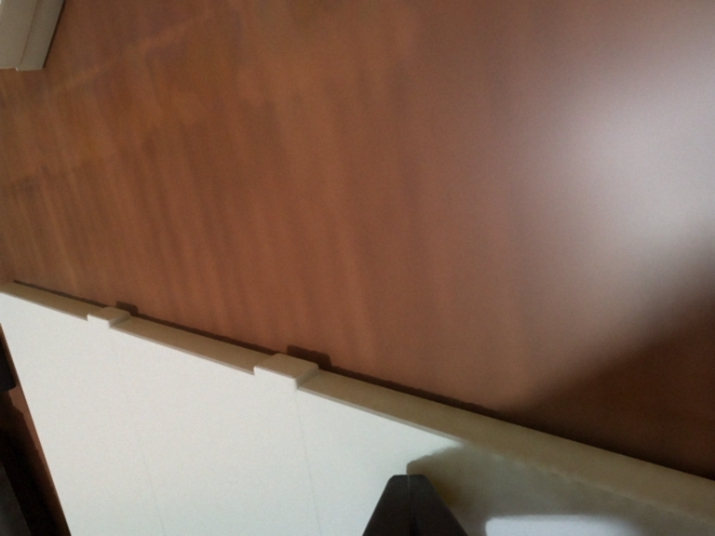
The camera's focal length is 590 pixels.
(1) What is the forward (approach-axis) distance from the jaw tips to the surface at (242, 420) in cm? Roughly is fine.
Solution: about 3 cm
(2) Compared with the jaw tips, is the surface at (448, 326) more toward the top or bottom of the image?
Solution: top
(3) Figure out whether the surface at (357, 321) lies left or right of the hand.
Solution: left
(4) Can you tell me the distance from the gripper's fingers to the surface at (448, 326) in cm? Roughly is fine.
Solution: about 3 cm
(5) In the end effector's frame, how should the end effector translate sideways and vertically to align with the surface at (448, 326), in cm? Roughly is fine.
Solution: right: 1 cm, up: 3 cm
